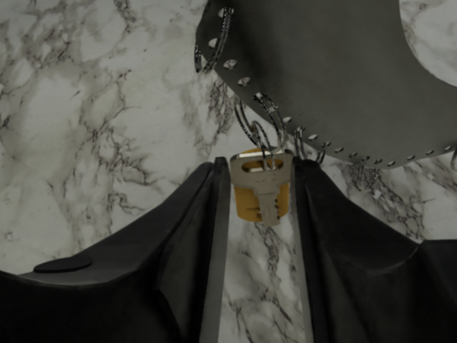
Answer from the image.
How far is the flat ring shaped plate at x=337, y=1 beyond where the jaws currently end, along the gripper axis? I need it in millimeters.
17 mm

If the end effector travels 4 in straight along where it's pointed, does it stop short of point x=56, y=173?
yes

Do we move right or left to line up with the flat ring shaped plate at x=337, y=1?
right

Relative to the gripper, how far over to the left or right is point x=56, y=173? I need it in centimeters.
18.1 cm left

